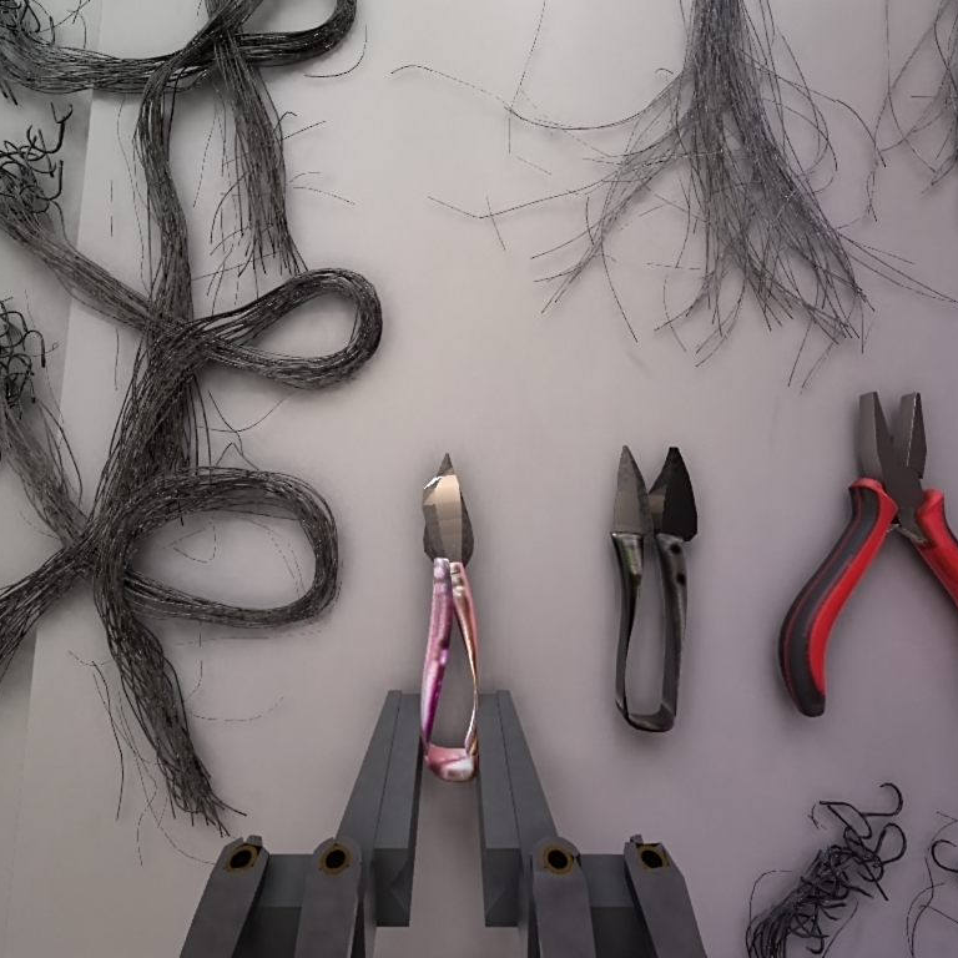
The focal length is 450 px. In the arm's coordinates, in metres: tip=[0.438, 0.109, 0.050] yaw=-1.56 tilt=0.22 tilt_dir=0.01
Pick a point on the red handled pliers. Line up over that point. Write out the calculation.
Red handled pliers: at (801, 638)
Going straight down, the gripper lands at: (449, 708)
Error right in the picture ≈ 0.123 m
Error up in the picture ≈ 0.029 m
Picture right, in the arm's axes = (cos(yaw), sin(yaw)) = (cos(-1.56), sin(-1.56)) = (0.011, -1.000)
Picture up, in the arm's axes = (-sin(yaw), cos(yaw)) = (1.000, 0.011)
Move = error right × picture right + error up × picture up = 0.123 × (0.011, -1.000) + 0.029 × (1.000, 0.011) = (0.030, -0.123) m
Target = tip + move = (0.438, 0.109) + (0.030, -0.123) = (0.468, -0.014) m
Distance to move = √(0.030² + (-0.123)²) = 0.127 m
Lined up to begin with (within 0.02 m)? 0.127 ≥ 0.02, so no
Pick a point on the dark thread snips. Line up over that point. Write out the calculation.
Dark thread snips: at (675, 493)
Going straight down, the gripper lands at: (449, 708)
Error right in the picture ≈ 0.085 m
Error up in the picture ≈ 0.079 m
Picture right, in the arm's axes = (cos(yaw), sin(yaw)) = (cos(-1.56), sin(-1.56)) = (0.011, -1.000)
Picture up, in the arm's axes = (-sin(yaw), cos(yaw)) = (1.000, 0.011)
Move = error right × picture right + error up × picture up = 0.085 × (0.011, -1.000) + 0.079 × (1.000, 0.011) = (0.080, -0.084) m
Target = tip + move = (0.438, 0.109) + (0.080, -0.084) = (0.518, 0.025) m
Distance to move = √(0.080² + (-0.084)²) = 0.116 m
Lined up to begin with (within 0.02 m)? 0.116 ≥ 0.02, so no
